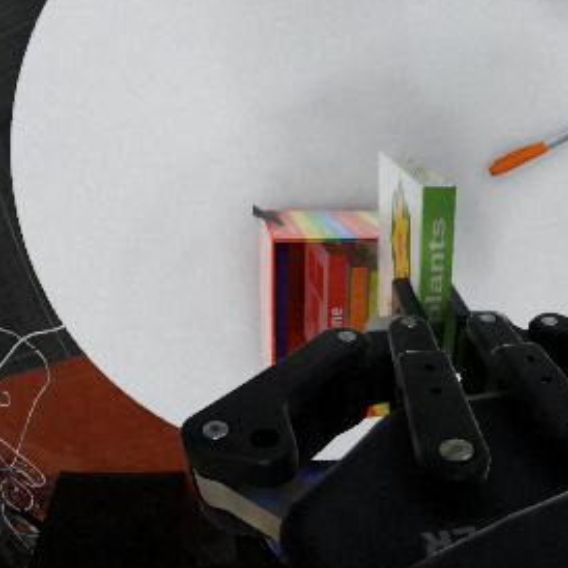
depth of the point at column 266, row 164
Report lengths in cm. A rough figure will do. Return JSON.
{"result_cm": 33}

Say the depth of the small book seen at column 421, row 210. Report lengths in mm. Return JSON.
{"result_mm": 130}

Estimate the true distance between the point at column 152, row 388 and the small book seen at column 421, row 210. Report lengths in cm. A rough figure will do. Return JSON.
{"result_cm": 33}

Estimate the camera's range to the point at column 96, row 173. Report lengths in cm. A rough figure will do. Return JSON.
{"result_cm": 32}

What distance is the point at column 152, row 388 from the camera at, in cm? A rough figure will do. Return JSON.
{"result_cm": 39}

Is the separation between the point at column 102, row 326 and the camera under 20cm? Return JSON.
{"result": false}

